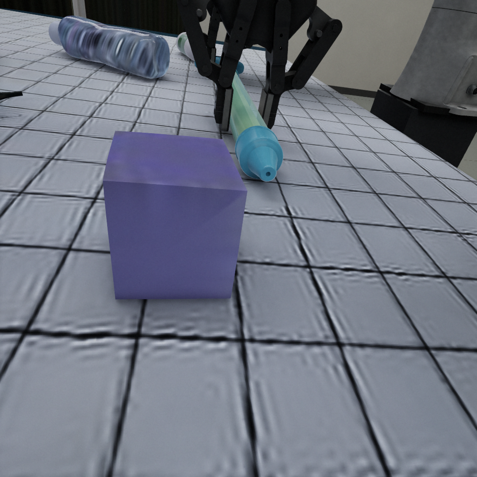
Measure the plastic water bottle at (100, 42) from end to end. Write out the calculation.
True span ≈ 16.0 cm
Opposite edges: (57, 32), (169, 60)
Span in the image = sqrt((169 - 57)^2 + (60 - 32)^2) = 115 px
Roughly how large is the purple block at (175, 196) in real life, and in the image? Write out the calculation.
True span ≈ 7.1 cm
Opposite edges: (175, 135), (175, 298)
Span in the image = 298 - 135 = 163 px
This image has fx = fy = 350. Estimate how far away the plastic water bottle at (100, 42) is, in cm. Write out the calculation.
Distance from the camera = focal length * true span / span in the image = 350 * 16.0 / 115 = 48.7 cm
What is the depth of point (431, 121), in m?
0.62
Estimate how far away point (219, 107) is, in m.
0.31
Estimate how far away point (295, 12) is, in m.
0.27
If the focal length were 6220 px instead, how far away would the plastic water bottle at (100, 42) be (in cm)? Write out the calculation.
Distance from the camera = focal length * true span / span in the image = 6220 * 16.0 / 115 = 865.4 cm
